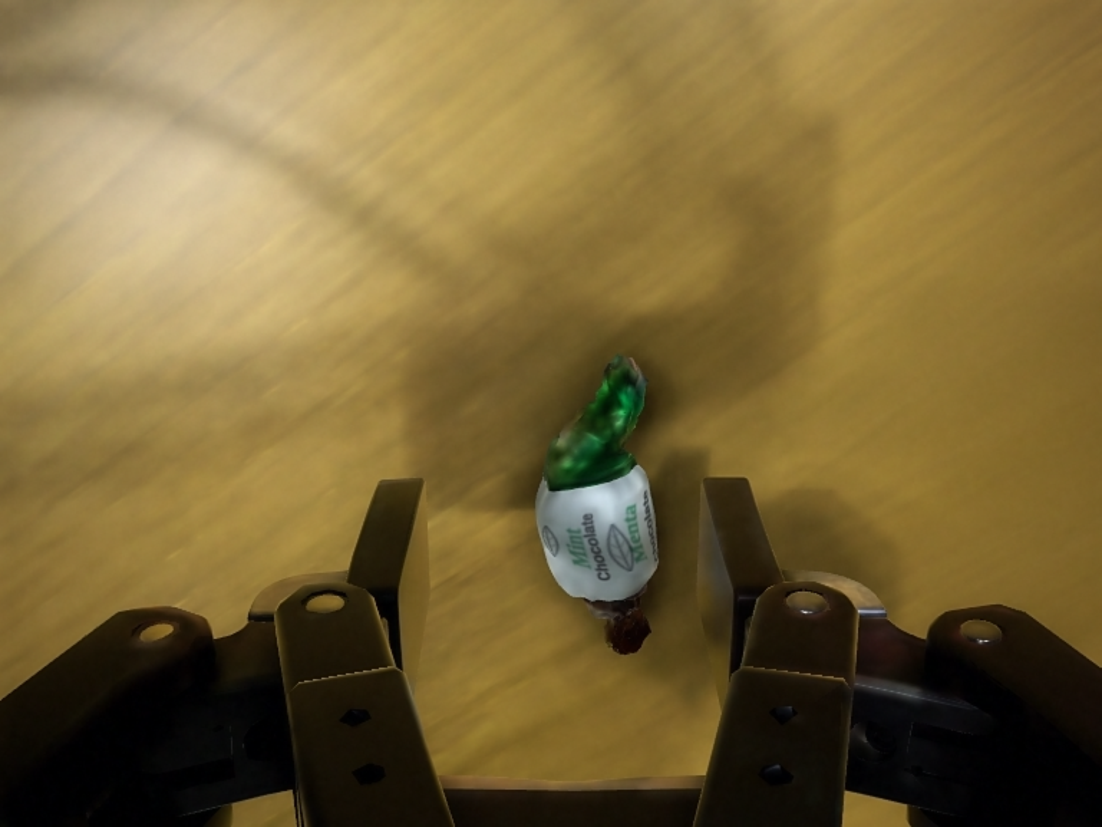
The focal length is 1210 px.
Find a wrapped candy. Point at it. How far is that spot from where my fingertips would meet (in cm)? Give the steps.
Where the fingertips would meet: at (563, 531), depth ≈ 19.0 cm
Wrapped candy: at (601, 536), depth ≈ 19.7 cm
Ahead = object depth − fingertip depth = 19.7 − 19.0 = 0.7 cm
Right of the fingertips ≈ 0.6 cm
Down from the fingertips ≈ 0.2 cm
Distance = √(ahead² + right² + down²) = √(0.7² + 0.6² + 0.2²) = 0.9 cm
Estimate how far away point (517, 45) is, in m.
0.19
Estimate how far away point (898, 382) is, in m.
0.21
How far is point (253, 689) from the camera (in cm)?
13.6
